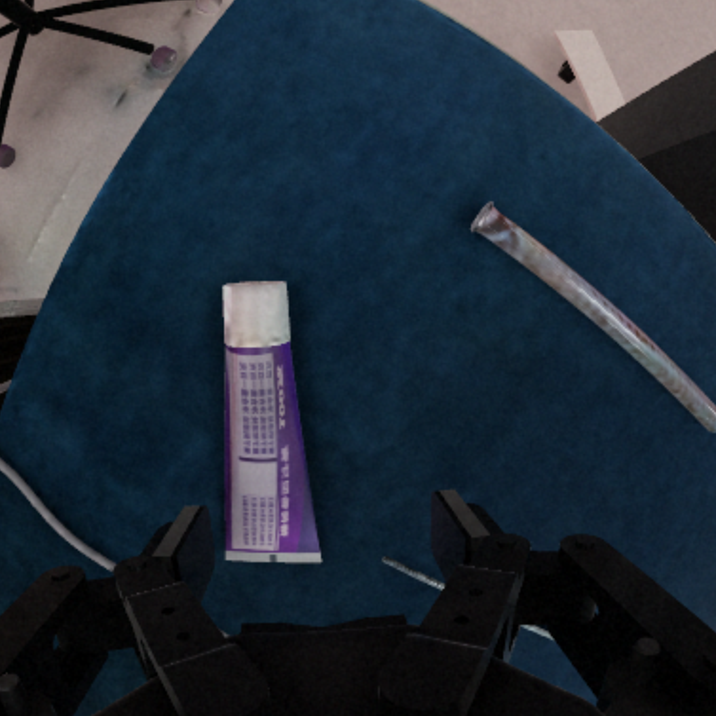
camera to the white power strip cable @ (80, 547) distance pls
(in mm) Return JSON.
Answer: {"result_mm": 266}
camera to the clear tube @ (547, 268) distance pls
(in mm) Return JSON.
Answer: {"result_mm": 241}
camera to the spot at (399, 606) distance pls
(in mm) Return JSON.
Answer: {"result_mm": 283}
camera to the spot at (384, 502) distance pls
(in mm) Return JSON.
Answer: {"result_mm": 273}
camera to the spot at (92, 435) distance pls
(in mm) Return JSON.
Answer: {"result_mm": 264}
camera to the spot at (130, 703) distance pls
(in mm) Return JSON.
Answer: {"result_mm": 56}
